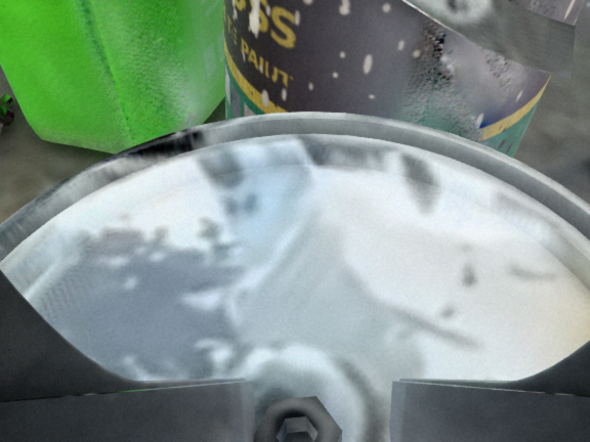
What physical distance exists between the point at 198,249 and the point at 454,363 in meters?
0.062

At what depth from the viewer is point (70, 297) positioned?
0.150 metres

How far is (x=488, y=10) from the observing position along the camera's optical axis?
22.7 cm

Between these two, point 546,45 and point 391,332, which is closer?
point 391,332

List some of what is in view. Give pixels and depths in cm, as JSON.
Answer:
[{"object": "steel nut", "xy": [277, 413], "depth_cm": 12.0}]

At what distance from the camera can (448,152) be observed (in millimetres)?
172

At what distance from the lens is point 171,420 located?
0.061 m

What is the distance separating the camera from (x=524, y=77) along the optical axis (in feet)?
0.918

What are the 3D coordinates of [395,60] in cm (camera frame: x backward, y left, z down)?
(-25.8, -3.8, -6.1)

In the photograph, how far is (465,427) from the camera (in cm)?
6.4

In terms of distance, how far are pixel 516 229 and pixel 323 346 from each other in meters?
0.054

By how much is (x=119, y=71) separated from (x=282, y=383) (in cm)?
25.0

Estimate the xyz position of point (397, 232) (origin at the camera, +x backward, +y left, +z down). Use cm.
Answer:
(-15.8, -2.4, 0.3)

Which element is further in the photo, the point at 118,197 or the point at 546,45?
the point at 546,45

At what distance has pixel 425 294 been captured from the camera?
0.482 feet

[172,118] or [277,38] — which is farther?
[172,118]

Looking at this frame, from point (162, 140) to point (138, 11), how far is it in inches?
7.16

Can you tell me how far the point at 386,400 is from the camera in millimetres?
132
